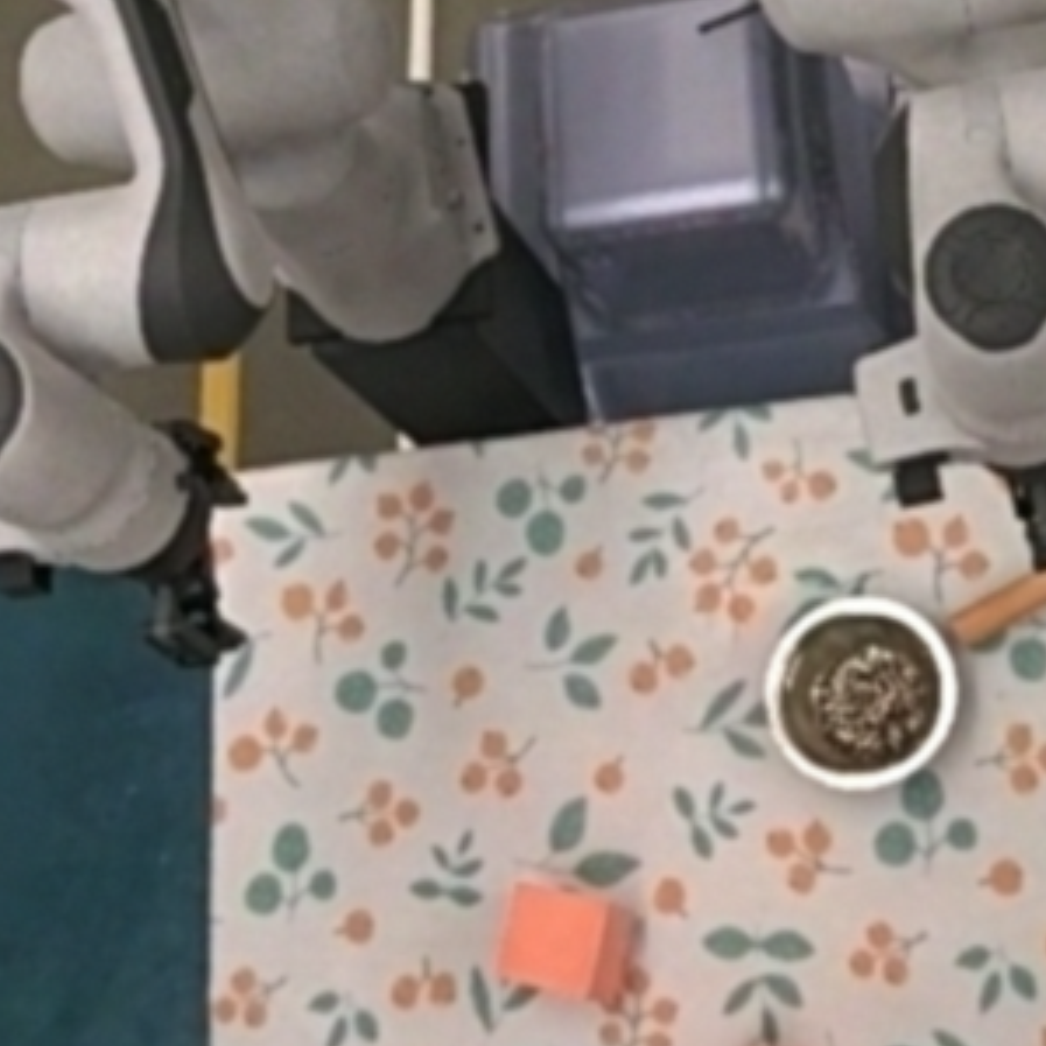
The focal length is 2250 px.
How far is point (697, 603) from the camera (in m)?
1.683
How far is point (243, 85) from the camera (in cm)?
144.6
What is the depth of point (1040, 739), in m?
1.598
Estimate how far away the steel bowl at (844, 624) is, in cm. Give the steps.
Physical size ≈ 13.4 cm
Opposite edges: (860, 598), (860, 786)
Apparent size = 786 − 598 = 188 px
Distance = focal length × physical size ÷ apparent size = 2250 × 13.4 ÷ 188 = 160.4 cm
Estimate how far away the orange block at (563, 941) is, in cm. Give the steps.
Physical size ≈ 9.3 cm
Opposite edges: (504, 927), (625, 956)
Apparent size = √((625 − 504)² + (956 − 927)²) = 124 px
Distance = focal length × physical size ÷ apparent size = 2250 × 9.3 ÷ 124 = 168.8 cm
